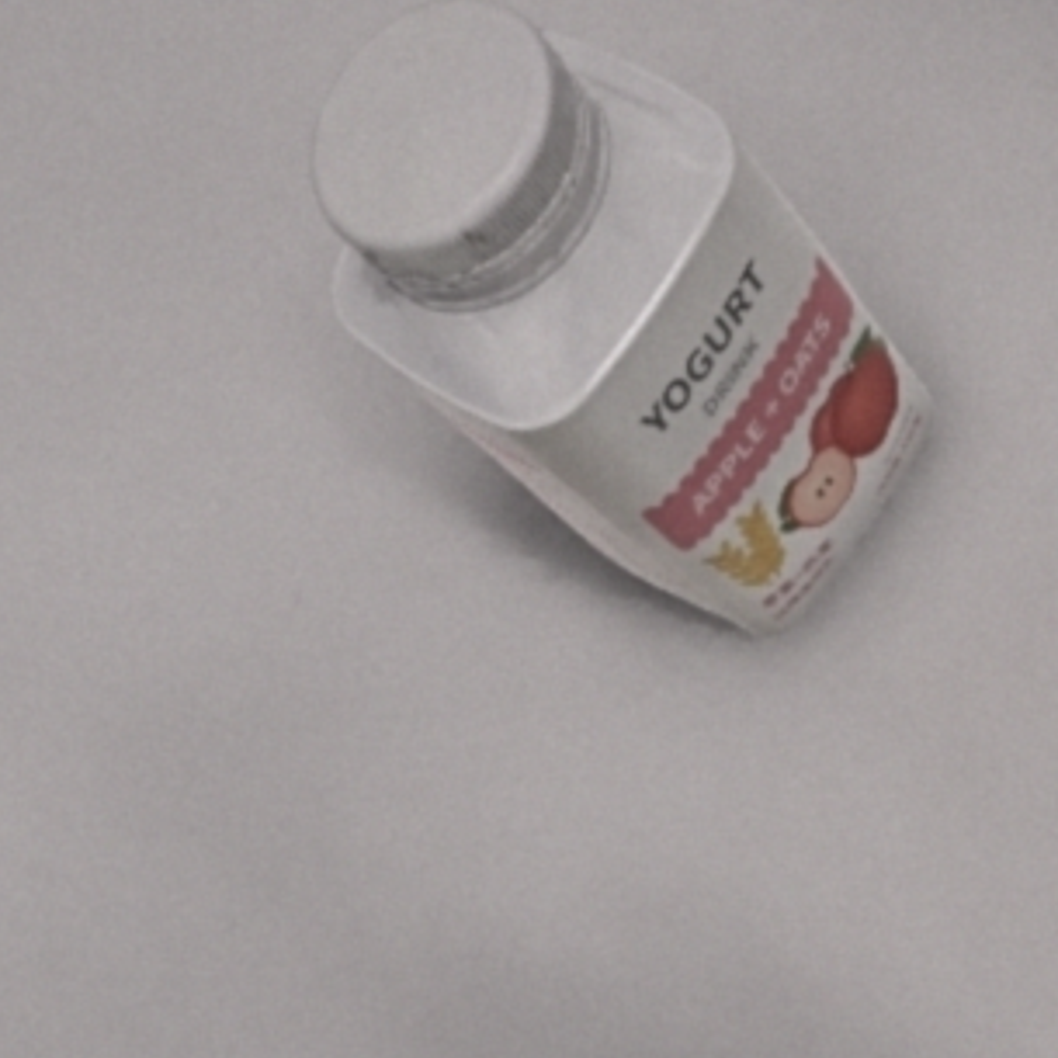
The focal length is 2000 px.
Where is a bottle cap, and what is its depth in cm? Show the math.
Location: (463, 78)
Edge pixels: (348, 242), (547, 43)
Span in pixels = sqrt((547 - 348)^2 + (242 - 43)^2) = 281 px
True span: about 3.8 cm
Depth = focal length * true span / span in pixels = 2000 * 3.8 / 281 = 27.0 cm
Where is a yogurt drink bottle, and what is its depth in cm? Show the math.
Location: (643, 376)
Edge pixels: (527, 485), (780, 193)
Span in pixels = sqrt((780 - 527)^2 + (485 - 193)^2) = 386 px
True span: about 6.0 cm
Depth = focal length * true span / span in pixels = 2000 * 6.0 / 386 = 31.1 cm
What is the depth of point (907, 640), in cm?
36.3
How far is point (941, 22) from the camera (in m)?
0.391
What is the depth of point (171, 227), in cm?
46.9
